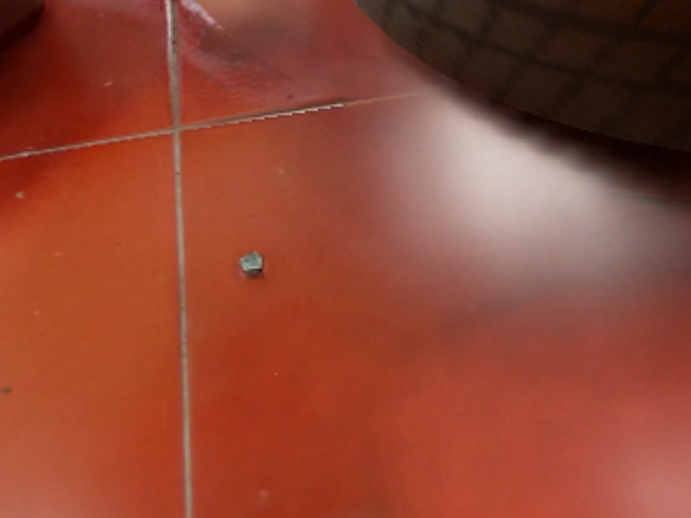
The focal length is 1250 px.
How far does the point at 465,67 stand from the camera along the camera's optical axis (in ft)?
2.219

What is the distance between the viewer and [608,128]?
2.131 ft

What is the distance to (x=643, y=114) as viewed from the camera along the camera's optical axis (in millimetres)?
627

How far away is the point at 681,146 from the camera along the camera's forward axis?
2.096 ft

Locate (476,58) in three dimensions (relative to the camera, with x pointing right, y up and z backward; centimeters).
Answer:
(6.8, 10.5, -66.5)

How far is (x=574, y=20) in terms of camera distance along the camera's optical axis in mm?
601

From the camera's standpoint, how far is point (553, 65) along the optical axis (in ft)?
2.070

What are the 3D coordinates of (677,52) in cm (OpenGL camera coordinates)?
(15.2, 9.5, -58.9)

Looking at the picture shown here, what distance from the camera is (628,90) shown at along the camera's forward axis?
0.619 m

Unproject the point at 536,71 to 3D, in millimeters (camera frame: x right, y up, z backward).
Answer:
(96, 94, -642)

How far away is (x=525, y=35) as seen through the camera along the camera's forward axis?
0.626 meters

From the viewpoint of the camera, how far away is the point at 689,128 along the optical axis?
623 mm
